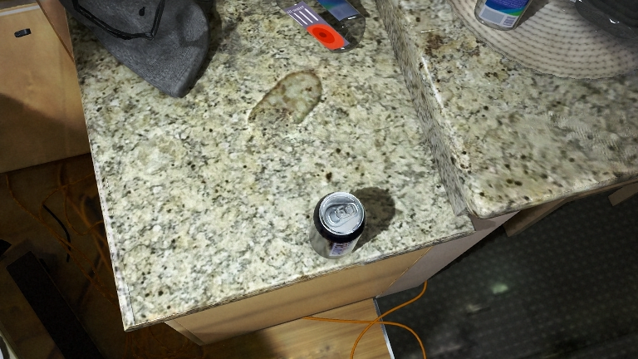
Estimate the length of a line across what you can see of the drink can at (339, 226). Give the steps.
Real size ≈ 6.3 cm
Endpoints: (313, 213), (359, 236)
Size in pixels = √((359 − 313)² + (236 − 213)²) = 51 px
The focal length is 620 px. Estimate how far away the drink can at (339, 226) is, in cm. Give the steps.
Distance = focal length × real size ÷ size in pixels = 620 × 6.3 ÷ 51 = 76.6 cm
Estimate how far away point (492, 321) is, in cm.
169.8
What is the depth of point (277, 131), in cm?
91.0
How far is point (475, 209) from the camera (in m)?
0.778
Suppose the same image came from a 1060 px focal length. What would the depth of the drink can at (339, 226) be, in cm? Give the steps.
Distance = focal length × real size ÷ size in pixels = 1060 × 6.3 ÷ 51 = 130.9 cm
